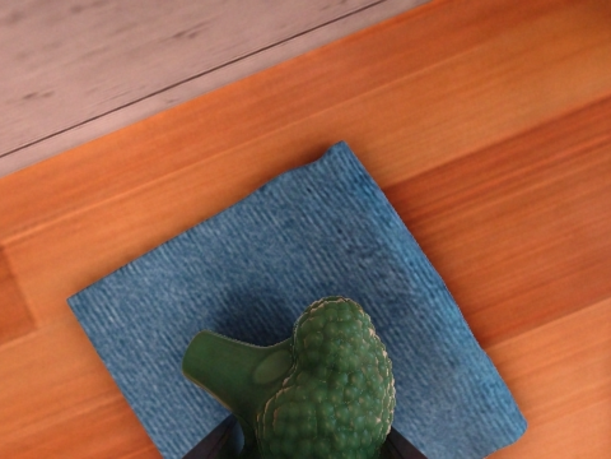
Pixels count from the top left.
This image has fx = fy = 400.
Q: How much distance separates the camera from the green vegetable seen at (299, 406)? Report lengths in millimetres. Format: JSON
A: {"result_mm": 79}
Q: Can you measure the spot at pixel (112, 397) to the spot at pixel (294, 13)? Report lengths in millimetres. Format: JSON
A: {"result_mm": 125}
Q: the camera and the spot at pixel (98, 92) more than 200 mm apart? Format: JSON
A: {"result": false}
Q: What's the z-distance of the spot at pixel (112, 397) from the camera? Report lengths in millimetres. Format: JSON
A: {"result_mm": 127}
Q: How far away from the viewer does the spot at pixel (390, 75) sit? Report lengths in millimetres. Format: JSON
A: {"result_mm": 125}
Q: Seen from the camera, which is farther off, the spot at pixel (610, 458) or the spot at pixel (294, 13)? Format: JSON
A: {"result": "spot at pixel (610, 458)"}
